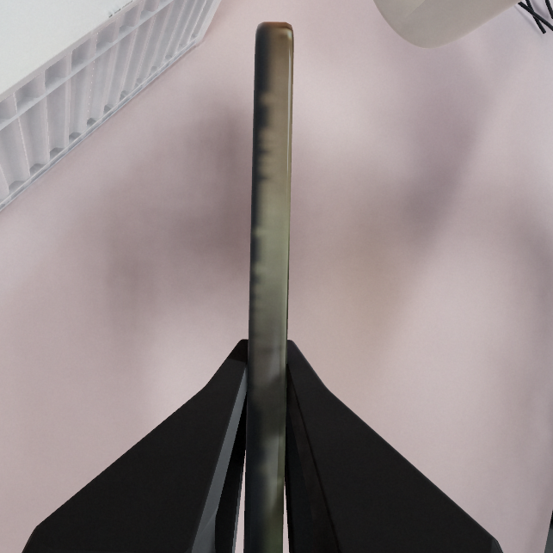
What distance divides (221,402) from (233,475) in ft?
0.10

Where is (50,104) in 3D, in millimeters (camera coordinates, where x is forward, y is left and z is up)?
(153, 96, 73)

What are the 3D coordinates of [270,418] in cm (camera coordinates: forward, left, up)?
(9.2, 0.2, -3.5)

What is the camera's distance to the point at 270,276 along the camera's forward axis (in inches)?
3.64

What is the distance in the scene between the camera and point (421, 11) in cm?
15.9

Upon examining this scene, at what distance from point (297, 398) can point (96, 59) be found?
0.17 meters

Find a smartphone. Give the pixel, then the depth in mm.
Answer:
[264,253], 92 mm

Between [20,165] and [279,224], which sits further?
[20,165]

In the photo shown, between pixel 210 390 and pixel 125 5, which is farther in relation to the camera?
pixel 125 5

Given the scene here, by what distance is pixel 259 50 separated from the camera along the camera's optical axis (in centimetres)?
9.3

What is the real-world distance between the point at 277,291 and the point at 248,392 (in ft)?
0.09

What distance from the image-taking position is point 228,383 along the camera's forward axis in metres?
0.08

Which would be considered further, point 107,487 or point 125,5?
point 125,5

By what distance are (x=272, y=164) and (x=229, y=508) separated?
0.08 m

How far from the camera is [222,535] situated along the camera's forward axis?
0.09 m

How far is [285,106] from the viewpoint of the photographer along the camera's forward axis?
0.09 m

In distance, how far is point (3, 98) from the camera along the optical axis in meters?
0.12

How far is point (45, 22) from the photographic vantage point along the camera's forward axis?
0.401 feet
